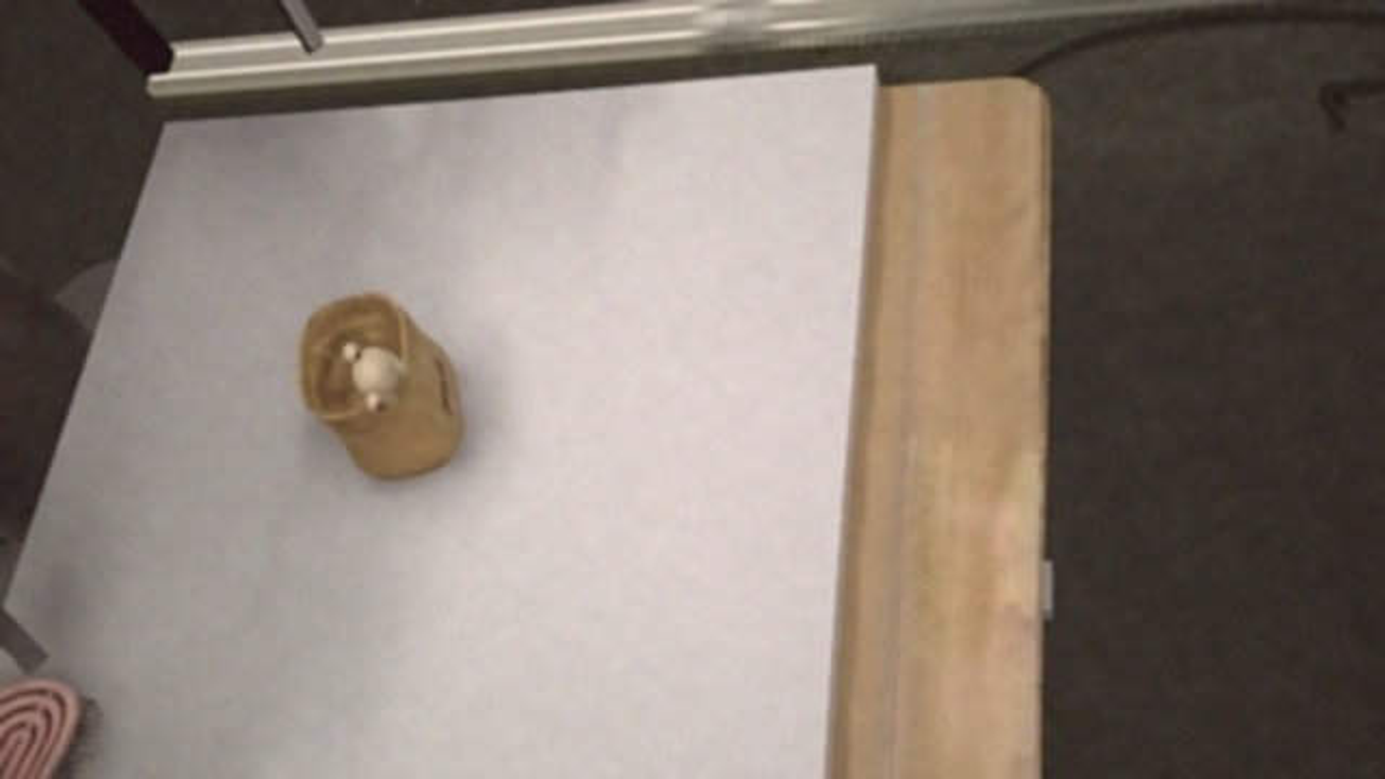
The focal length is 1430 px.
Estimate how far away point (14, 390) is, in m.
0.921
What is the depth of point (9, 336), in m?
0.912
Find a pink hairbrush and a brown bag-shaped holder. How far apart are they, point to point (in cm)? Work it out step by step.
Pink hairbrush: at (37, 754), depth: about 74.9 cm
Brown bag-shaped holder: at (360, 373), depth: about 72.4 cm
Difference across the image: about 26.5 cm
Depth difference = 74.9 - 72.4 = 2.5 cm
Total distance = sqrt(difference across the image^2 + depth difference^2) = sqrt(26.5^2 + 2.5^2) = 26.6 cm
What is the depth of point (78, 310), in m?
1.376
